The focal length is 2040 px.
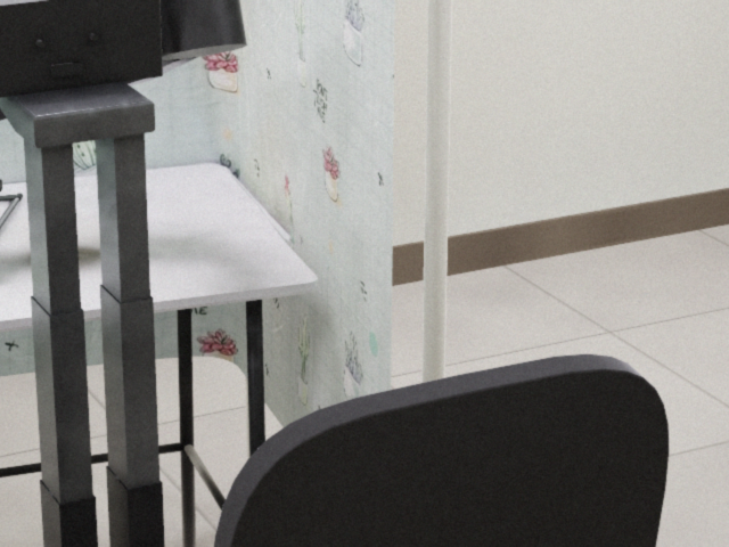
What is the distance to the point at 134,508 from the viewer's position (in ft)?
8.91

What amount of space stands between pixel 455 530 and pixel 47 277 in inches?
35.33

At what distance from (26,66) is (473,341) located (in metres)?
2.31

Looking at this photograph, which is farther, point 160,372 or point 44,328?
point 160,372

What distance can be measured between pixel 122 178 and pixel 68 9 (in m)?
0.22

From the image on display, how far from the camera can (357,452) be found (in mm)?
1734

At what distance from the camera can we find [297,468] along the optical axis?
1.71 meters

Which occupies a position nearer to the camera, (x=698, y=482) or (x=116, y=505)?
(x=116, y=505)

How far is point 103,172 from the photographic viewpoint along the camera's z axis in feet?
8.50

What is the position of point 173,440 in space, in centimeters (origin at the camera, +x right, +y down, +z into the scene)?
(-39.4, 34.5, 421.5)

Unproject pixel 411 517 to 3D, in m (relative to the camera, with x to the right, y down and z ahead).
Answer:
(0.042, 0.215, 1.801)

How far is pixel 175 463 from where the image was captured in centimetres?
411.7

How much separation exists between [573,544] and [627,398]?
0.520 ft

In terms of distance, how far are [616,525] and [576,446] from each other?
12.1 cm

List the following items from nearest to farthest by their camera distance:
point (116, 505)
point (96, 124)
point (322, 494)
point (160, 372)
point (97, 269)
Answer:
point (322, 494), point (96, 124), point (116, 505), point (97, 269), point (160, 372)

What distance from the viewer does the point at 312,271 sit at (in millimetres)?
3063

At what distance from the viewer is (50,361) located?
8.518 feet

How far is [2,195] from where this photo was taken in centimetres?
338.6

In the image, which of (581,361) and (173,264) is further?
(173,264)

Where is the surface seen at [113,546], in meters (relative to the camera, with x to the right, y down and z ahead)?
(-0.344, 0.374, 2.798)

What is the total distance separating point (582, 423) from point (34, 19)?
1017 millimetres

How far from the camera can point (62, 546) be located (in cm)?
268.4

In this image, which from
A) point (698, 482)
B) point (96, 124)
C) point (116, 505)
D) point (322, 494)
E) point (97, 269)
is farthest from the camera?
point (698, 482)
